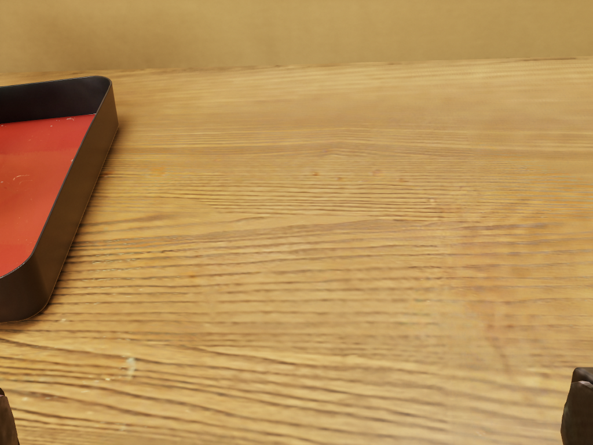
<question>How much more distant from the viewpoint is pixel (11, 260) than pixel (581, 373)?</question>
<answer>approx. 306 millimeters</answer>
<question>How much more distant from the viewpoint is pixel (114, 200) than pixel (120, 285)?</question>
<answer>approx. 76 millimeters</answer>
<question>Taking depth into account, what's the distance between pixel (581, 373) and pixel (314, 212)?</question>
<answer>approx. 330 millimeters</answer>
<question>Could you estimate how far pixel (314, 212) is from the camera?</question>
<answer>approx. 417 millimeters</answer>
<question>Say how far pixel (493, 186) is from pixel (120, 285).</question>
<answer>approx. 270 millimeters</answer>
<question>Looking at this photo, what's the depth of pixel (34, 174)?</question>
<answer>approx. 479 millimeters</answer>
<question>depth from camera for pixel (493, 186)</question>
<answer>approx. 420 millimeters</answer>
